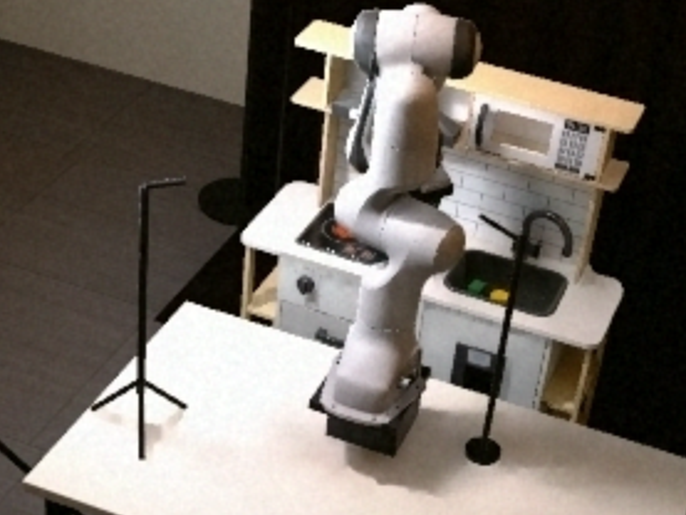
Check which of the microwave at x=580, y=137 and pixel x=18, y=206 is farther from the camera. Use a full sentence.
Between pixel x=18, y=206 and the microwave at x=580, y=137, the one that lies farther from the camera is pixel x=18, y=206.
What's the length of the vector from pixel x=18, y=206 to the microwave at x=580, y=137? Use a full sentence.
The 3D distance between pixel x=18, y=206 and the microwave at x=580, y=137 comes to 1.89 metres.
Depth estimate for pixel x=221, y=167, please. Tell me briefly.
Looking through the camera, pixel x=221, y=167 is about 4.54 metres away.
